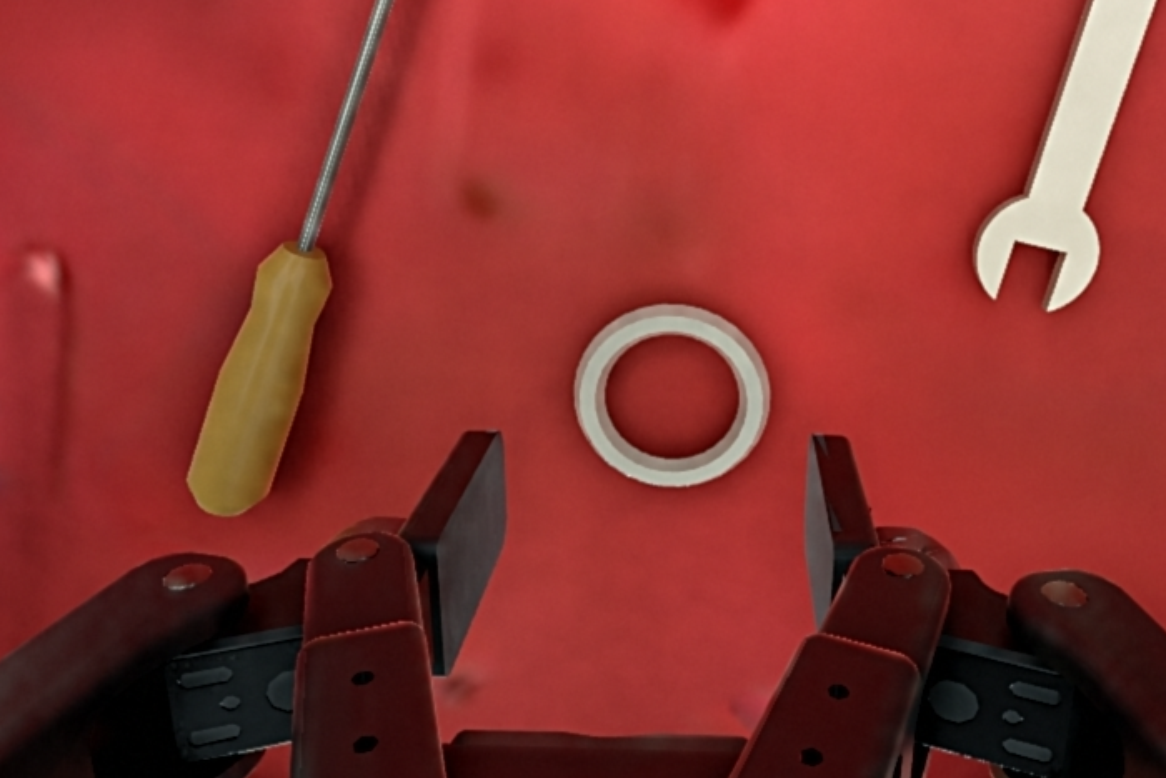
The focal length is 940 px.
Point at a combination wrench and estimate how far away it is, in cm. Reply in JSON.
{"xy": [1055, 189], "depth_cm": 18.4}
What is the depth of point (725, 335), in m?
0.192
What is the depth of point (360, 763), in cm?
7.9
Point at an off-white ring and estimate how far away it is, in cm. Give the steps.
Location: (605, 345)
Edge pixels: (574, 395), (769, 395)
Apparent size = 769 - 574 = 195 px
Physical size ≈ 4.0 cm
Depth = focal length * physical size / apparent size = 940 * 4.0 / 195 = 19.3 cm
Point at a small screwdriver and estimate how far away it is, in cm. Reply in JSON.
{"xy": [267, 350], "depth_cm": 18.5}
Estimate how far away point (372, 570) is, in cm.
11.3
